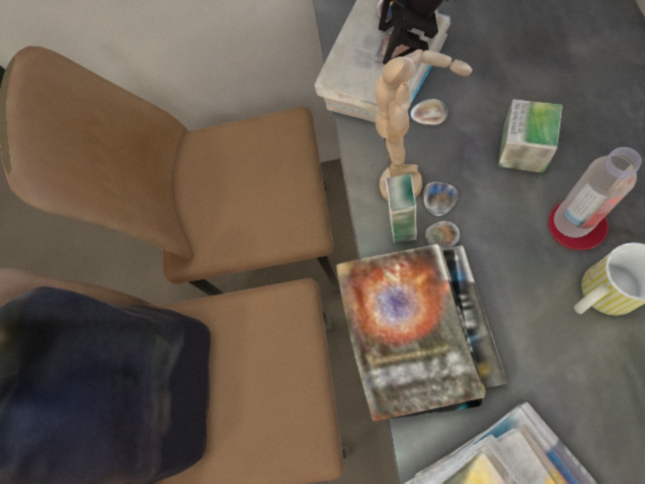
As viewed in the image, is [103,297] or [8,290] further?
[103,297]

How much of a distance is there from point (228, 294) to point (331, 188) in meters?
0.698

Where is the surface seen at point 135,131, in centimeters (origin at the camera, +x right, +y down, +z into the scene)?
(-46.7, -27.6, 116.0)

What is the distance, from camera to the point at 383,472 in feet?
4.376

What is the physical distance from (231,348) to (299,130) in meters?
0.596

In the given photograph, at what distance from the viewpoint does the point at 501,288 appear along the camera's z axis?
726 millimetres

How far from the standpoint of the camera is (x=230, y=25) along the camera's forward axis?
43.75 inches

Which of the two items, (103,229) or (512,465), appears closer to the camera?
(512,465)

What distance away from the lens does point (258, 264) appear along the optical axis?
1.159m

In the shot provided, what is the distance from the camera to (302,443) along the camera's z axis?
38.37 inches

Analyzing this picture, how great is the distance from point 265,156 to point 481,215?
2.146ft

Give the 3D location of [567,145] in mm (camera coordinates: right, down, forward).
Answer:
(419, -164, 793)

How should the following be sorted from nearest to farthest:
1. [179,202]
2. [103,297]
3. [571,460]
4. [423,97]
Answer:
[571,460], [423,97], [103,297], [179,202]

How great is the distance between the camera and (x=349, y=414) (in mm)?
1404

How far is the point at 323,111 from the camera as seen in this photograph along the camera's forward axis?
1457 millimetres

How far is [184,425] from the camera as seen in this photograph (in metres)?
0.926

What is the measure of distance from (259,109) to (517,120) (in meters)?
0.858
